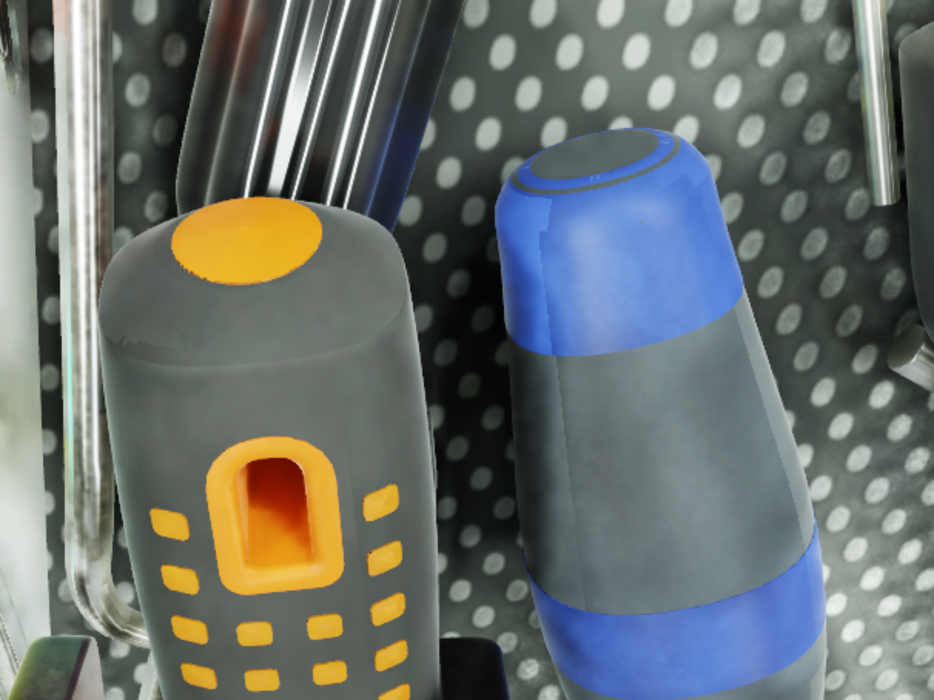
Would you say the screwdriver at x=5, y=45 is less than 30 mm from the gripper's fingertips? Nope
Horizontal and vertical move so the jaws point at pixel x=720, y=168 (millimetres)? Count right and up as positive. 53, 53
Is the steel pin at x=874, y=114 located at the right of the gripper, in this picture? Yep
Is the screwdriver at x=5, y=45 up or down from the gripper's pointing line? up
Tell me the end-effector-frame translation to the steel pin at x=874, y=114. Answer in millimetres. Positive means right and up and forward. 68, 60, 27
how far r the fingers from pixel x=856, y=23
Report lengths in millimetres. 100
